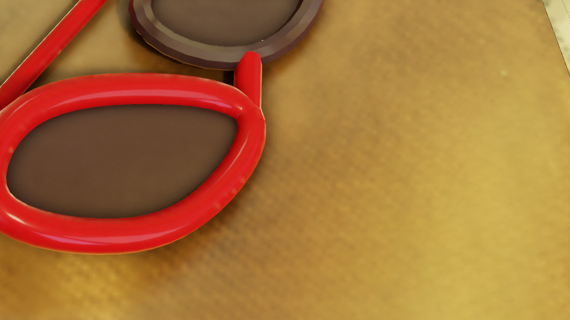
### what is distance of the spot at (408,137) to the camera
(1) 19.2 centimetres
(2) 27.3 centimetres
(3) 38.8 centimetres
(3) 38.8 centimetres

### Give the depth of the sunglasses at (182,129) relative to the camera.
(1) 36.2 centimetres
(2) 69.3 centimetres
(1) 36.2 centimetres

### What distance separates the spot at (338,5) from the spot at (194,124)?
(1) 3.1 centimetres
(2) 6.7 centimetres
(2) 6.7 centimetres

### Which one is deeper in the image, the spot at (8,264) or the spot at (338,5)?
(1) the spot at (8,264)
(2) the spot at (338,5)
(2) the spot at (338,5)

